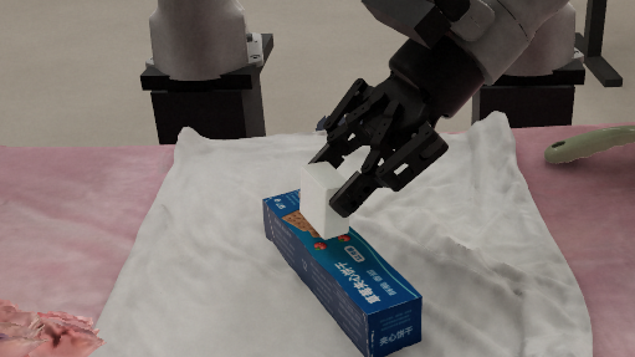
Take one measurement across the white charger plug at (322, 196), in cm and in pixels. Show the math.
True span: about 7.0 cm
Endpoints: (319, 161), (327, 238)
Span in pixels = sqrt((327 - 319)^2 + (238 - 161)^2) = 77 px
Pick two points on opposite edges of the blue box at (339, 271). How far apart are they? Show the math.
True span: about 6.8 cm
Endpoints: (313, 294), (371, 245)
Span in pixels = sqrt((371 - 313)^2 + (294 - 245)^2) = 76 px
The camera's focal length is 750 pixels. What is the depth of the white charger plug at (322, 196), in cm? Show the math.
Depth = focal length * true span / span in pixels = 750 * 7.0 / 77 = 68.2 cm
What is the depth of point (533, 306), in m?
0.636
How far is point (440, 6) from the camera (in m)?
0.593
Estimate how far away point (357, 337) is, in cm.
60.5
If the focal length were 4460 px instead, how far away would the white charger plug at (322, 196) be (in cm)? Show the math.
Depth = focal length * true span / span in pixels = 4460 * 7.0 / 77 = 405.5 cm
